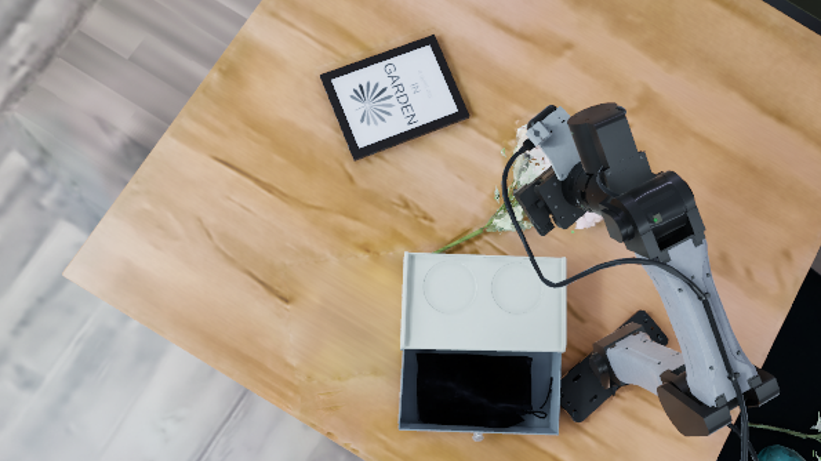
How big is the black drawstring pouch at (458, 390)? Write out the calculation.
Physical span ≈ 17.0 cm
Opposite edges: (417, 390), (530, 390)
Apparent span = 530 − 417 = 113 px
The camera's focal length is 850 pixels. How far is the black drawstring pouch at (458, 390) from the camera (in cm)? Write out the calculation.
Depth = focal length × physical span ÷ apparent span = 850 × 17.0 ÷ 113 = 127.9 cm
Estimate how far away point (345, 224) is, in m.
1.342
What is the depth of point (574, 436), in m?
1.313
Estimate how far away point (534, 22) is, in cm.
145.2
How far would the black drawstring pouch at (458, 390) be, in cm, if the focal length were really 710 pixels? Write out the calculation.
Depth = focal length × physical span ÷ apparent span = 710 × 17.0 ÷ 113 = 106.8 cm
